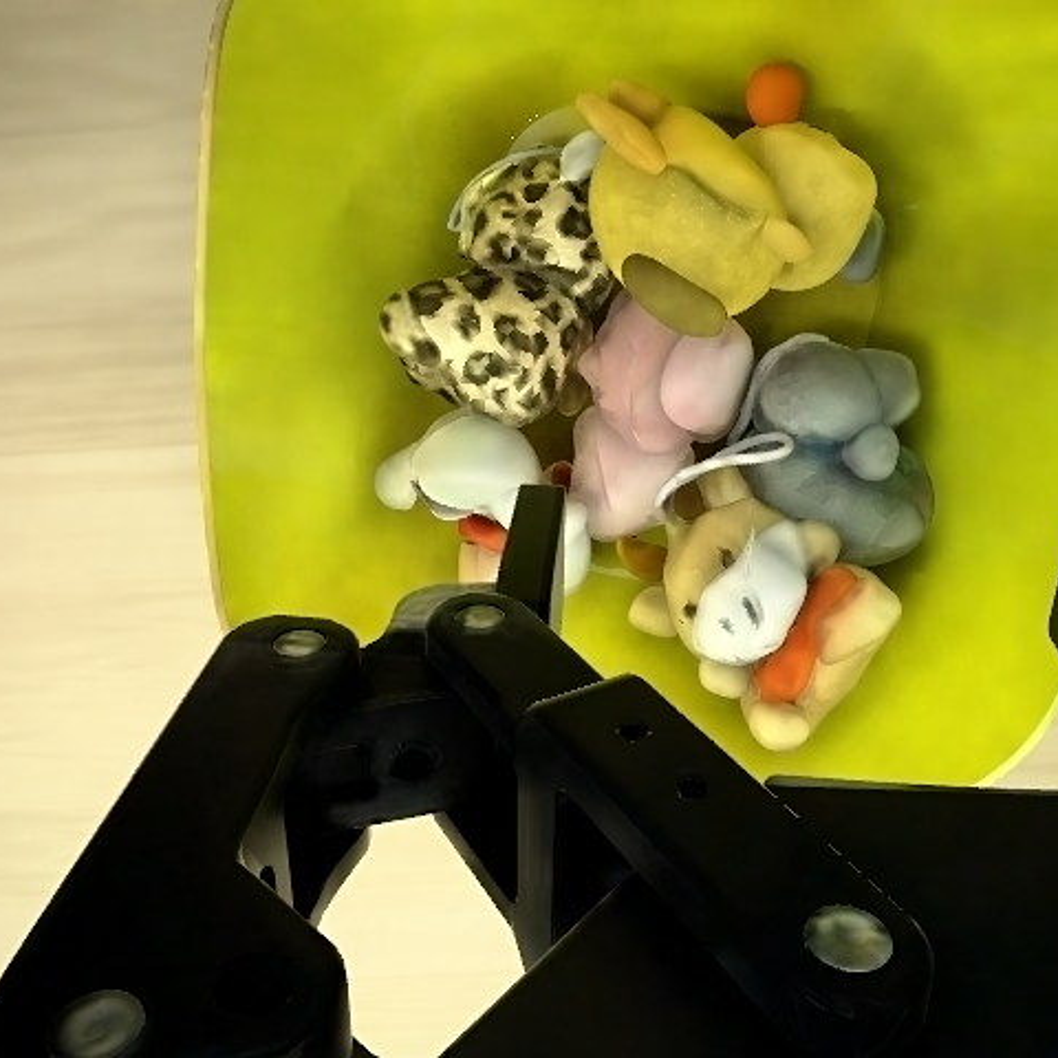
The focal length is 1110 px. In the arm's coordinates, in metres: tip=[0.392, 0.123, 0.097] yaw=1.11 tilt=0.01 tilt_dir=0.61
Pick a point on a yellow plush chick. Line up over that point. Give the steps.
Yellow plush chick: pixel (799, 199)
Going straight down, the gripper lands at: (740, 335)
Error right in the picture ~ 0.008 m
Error up in the picture ~ 0.035 m
Picture right, in the arm's axes = (cos(yaw), sin(yaw)) = (cos(1.11), sin(1.11)) = (0.445, 0.896)
Picture up, in the arm's axes = (-sin(yaw), cos(yaw)) = (-0.896, 0.445)
Move = error right * picture right + error up * picture up = 0.008 * (0.445, 0.896) + 0.035 * (-0.896, 0.445) = (-0.028, 0.023) m
Goal = tip + move = (0.392, 0.123) + (-0.028, 0.023) = (0.364, 0.146) m
Length of the move = sqrt((-0.028)**2 + 0.023**2) = 0.036 m
Lined up before the move (within 0.02 m)? 0.036 >= 0.02, so no
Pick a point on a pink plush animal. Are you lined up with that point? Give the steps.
Pink plush animal: pixel (644, 408)
Going straight down, the gripper lands at: (740, 335)
Error right in the picture ~ -0.022 m
Error up in the picture ~ -0.016 m
Picture right, in the arm's axes = (cos(yaw), sin(yaw)) = (cos(1.11), sin(1.11)) = (0.445, 0.896)
Picture up, in the arm's axes = (-sin(yaw), cos(yaw)) = (-0.896, 0.445)
Move = error right * picture right + error up * picture up = -0.022 * (0.445, 0.896) + (-0.016) * (-0.896, 0.445) = (0.005, -0.027) m
Goal = tip + move = (0.392, 0.123) + (0.005, -0.027) = (0.397, 0.096) m
Length of the move = sqrt(0.005**2 + (-0.027)**2) = 0.027 m
Lined up (within 0.02 m)? 0.027 >= 0.02, so no
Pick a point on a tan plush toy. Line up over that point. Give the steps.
Tan plush toy: pixel (792, 594)
Going straight down, the gripper lands at: (740, 335)
Error right in the picture ~ 0.013 m
Error up in the picture ~ -0.048 m
Picture right, in the arm's axes = (cos(yaw), sin(yaw)) = (cos(1.11), sin(1.11)) = (0.445, 0.896)
Picture up, in the arm's axes = (-sin(yaw), cos(yaw)) = (-0.896, 0.445)
Move = error right * picture right + error up * picture up = 0.013 * (0.445, 0.896) + (-0.048) * (-0.896, 0.445) = (0.049, -0.010) m
Goal = tip + move = (0.392, 0.123) + (0.049, -0.010) = (0.441, 0.113) m
Length of the move = sqrt(0.049**2 + (-0.010)**2) = 0.050 m
Lined up before the move (within 0.02 m)? 0.050 >= 0.02, so no
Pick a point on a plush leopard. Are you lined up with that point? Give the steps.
Plush leopard: pixel (534, 320)
Going straight down, the gripper lands at: (740, 335)
Error right in the picture ~ -0.049 m
Error up in the picture ~ 0.006 m
Picture right, in the arm's axes = (cos(yaw), sin(yaw)) = (cos(1.11), sin(1.11)) = (0.445, 0.896)
Picture up, in the arm's axes = (-sin(yaw), cos(yaw)) = (-0.896, 0.445)
Move = error right * picture right + error up * picture up = -0.049 * (0.445, 0.896) + 0.006 * (-0.896, 0.445) = (-0.027, -0.041) m
Goal = tip + move = (0.392, 0.123) + (-0.027, -0.041) = (0.365, 0.082) m
Length of the move = sqrt((-0.027)**2 + (-0.041)**2) = 0.049 m
Lined up (within 0.02 m)? 0.049 >= 0.02, so no
